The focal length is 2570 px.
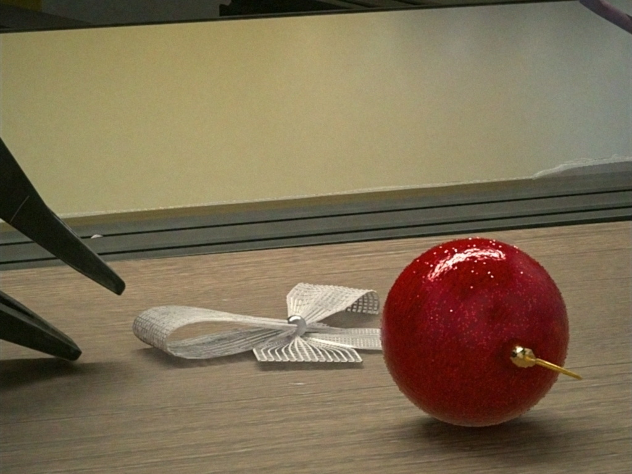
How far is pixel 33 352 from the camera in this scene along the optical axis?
0.682 m

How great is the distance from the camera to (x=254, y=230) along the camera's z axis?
85.0 centimetres

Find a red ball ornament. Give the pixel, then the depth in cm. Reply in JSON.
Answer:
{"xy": [498, 317], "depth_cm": 57.9}

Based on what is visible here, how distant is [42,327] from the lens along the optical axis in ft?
2.158

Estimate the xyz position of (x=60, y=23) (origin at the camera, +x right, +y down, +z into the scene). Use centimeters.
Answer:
(-21.1, -17.6, 212.2)

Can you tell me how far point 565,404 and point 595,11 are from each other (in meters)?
0.401

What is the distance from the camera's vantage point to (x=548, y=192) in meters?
0.911

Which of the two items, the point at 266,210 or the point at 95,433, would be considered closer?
the point at 95,433

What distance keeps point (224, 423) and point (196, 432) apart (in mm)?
11

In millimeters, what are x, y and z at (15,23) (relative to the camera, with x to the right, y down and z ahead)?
(-249, -177, 2130)

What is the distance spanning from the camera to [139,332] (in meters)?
0.679

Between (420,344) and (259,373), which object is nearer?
(420,344)

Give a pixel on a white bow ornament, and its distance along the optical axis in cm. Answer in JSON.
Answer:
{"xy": [317, 345], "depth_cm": 68.3}

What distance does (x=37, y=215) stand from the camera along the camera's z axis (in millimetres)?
637

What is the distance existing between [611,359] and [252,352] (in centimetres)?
9.4

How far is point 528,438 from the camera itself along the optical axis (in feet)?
1.944

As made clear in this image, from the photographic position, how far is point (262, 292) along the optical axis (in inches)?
29.71

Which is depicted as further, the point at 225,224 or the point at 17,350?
the point at 225,224

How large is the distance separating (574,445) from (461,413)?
0.027m
